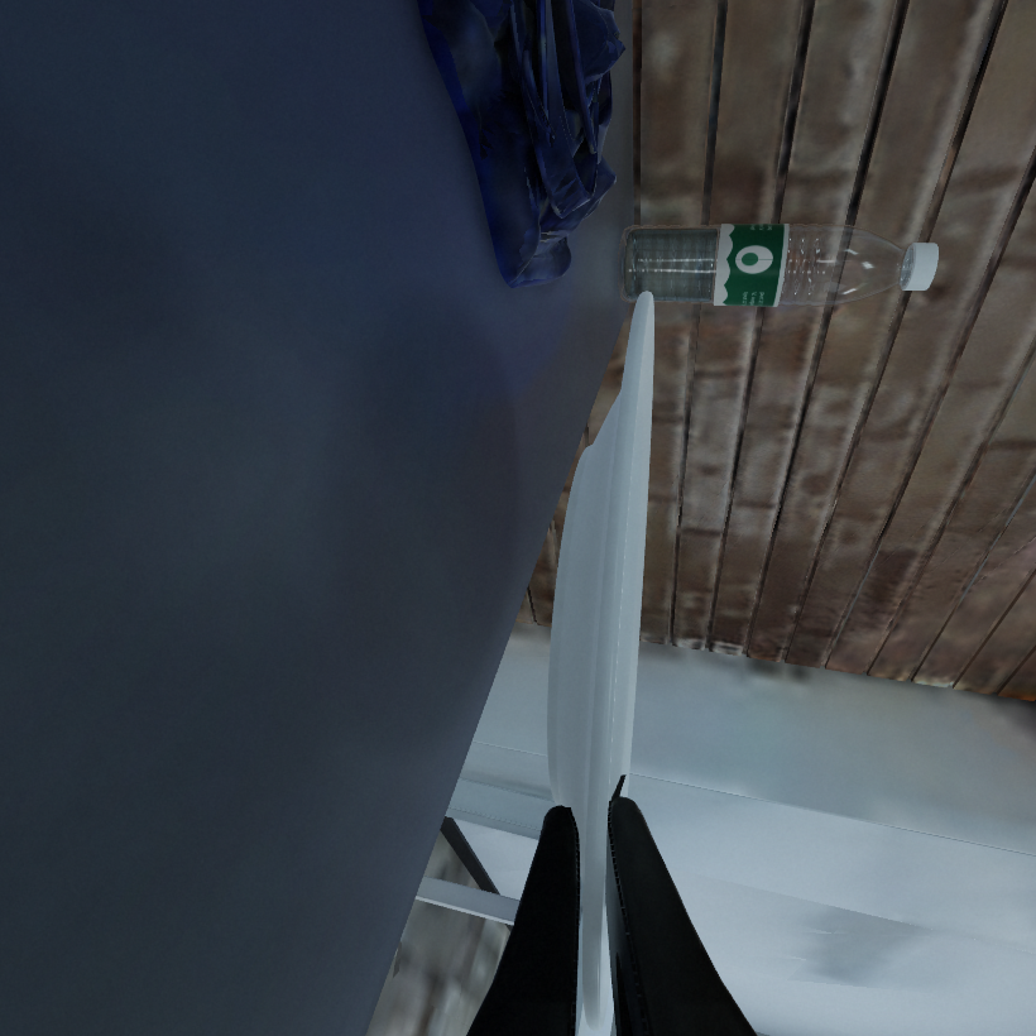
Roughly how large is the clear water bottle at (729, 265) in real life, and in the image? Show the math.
Actual size ≈ 22.3 cm
Endpoints: (617, 265), (913, 265)
Apparent size = 913 - 617 = 296 px
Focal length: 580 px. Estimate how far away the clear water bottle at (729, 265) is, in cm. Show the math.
Depth = focal length · actual size / apparent size = 580 · 22.3 / 296 = 43.7 cm
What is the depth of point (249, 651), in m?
0.124
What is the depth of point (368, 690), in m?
0.172
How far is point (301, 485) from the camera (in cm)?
13.5
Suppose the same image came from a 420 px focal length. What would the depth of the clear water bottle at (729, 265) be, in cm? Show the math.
Depth = focal length · actual size / apparent size = 420 · 22.3 / 296 = 31.6 cm
